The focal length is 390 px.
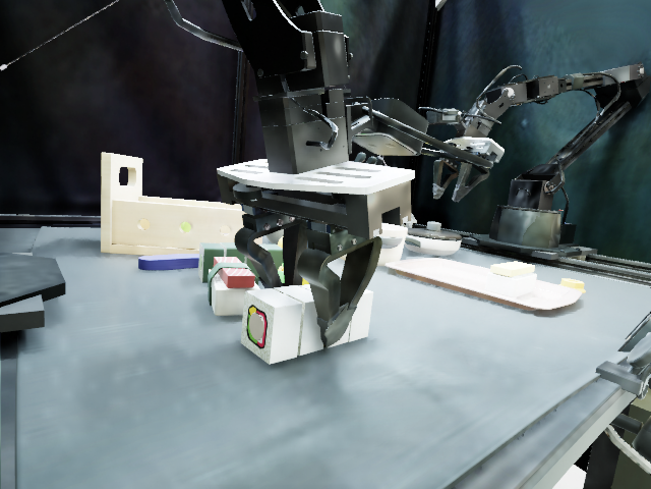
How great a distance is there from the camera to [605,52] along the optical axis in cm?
87.6

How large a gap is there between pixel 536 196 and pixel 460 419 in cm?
71.6

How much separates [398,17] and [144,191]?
843 millimetres

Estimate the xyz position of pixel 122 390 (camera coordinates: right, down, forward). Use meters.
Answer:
(-0.105, 0.075, 0.201)

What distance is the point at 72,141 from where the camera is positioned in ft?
2.210

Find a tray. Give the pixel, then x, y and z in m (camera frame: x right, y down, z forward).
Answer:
(461,281), at (0.182, 0.050, 0.524)

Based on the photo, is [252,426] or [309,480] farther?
[252,426]

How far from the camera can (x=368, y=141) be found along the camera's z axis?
0.289m

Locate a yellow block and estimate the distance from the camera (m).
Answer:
(511, 267), 0.477 m

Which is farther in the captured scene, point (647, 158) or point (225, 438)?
point (647, 158)

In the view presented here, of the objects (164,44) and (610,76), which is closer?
(164,44)

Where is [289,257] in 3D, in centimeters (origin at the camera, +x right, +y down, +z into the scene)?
(-2.8, 1.0, 29.9)

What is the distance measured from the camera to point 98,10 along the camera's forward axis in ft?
2.179

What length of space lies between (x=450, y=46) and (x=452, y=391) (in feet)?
3.785

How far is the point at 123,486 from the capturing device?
14.1 centimetres

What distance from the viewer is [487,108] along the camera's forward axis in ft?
2.417

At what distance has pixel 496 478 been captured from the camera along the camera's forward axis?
16.5cm

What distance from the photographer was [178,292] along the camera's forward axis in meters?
0.371

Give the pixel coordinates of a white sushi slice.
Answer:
(295, 292)

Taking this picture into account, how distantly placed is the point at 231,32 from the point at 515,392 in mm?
842
